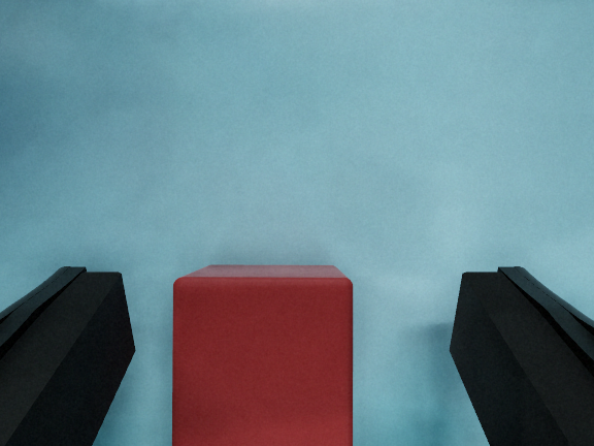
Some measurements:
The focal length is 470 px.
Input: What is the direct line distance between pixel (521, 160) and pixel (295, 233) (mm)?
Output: 62
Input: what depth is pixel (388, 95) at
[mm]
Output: 122
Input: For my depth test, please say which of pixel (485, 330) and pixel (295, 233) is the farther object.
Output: pixel (295, 233)
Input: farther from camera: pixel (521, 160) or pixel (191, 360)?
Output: pixel (521, 160)
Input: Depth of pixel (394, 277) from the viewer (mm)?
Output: 121
